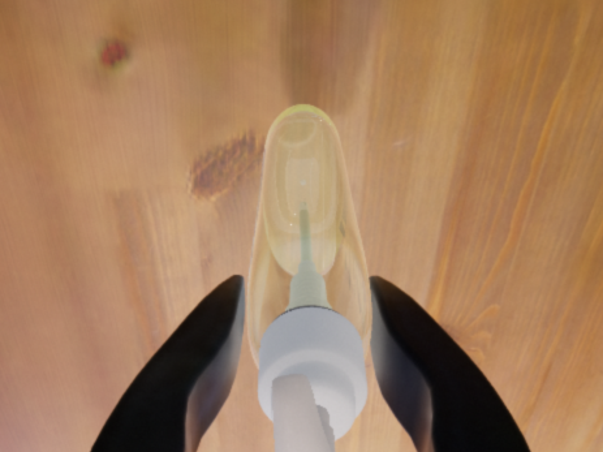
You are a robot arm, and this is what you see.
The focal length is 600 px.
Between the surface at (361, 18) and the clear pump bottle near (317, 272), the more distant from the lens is the surface at (361, 18).
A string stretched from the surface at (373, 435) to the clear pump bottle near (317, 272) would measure 13.4 inches.
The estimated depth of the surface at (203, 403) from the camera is 5.8 inches.
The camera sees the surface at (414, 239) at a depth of 13.9 inches.
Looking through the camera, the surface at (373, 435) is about 18.2 inches away.
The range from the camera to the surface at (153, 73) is 11.7 inches.
